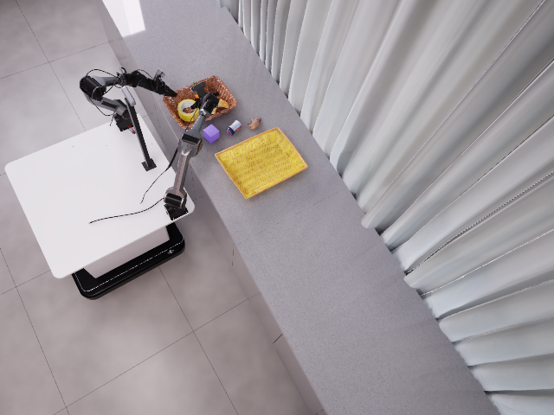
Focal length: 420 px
> Is point (500, 226) out past 0.74 m from the camera?
yes
> The yellow wicker basket at (297, 169) — depth? (in meters)
About 2.18 m from the camera.
> Is point (319, 9) nearer than 0.7 m to the camera or not?
no
> How far does point (272, 143) lie from the point of view of this shot? (in meters)
It's roughly 2.25 m from the lens.
> Quick one: depth of point (421, 112)? (in meters)
It's roughly 1.51 m from the lens.
